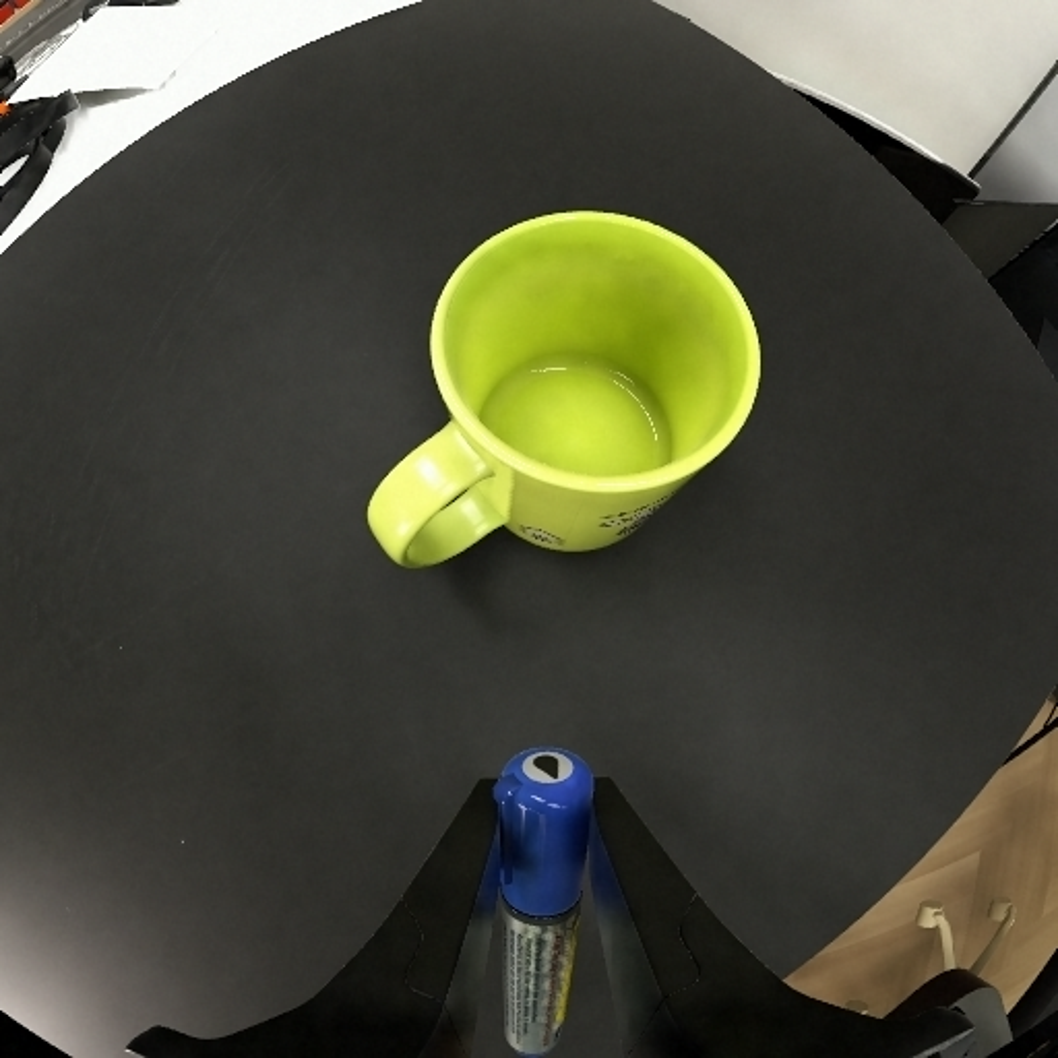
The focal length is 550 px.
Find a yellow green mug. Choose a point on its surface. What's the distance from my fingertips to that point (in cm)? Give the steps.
Where the fingertips would meet: at (537, 793), depth ≈ 10.0 cm
Yellow green mug: at (561, 416), depth ≈ 21.6 cm
Forward = object depth - fingertip depth = 21.6 - 10.0 = 11.6 cm
Right of the fingertips ≈ 1.1 cm
Down from the fingertips ≈ -9.8 cm
Distance = sqrt(forward^2 + right^2 + down^2) = sqrt(11.6^2 + 1.1^2 + (-9.8)^2) = 15.2 cm
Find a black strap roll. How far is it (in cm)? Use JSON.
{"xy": [46, 149], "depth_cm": 30.4}
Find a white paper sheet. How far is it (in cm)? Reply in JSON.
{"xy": [139, 58], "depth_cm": 32.6}
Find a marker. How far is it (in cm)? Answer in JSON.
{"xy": [532, 1025], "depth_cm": 10.7}
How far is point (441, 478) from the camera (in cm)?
13.7
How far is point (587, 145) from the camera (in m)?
0.26
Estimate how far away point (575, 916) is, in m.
0.10
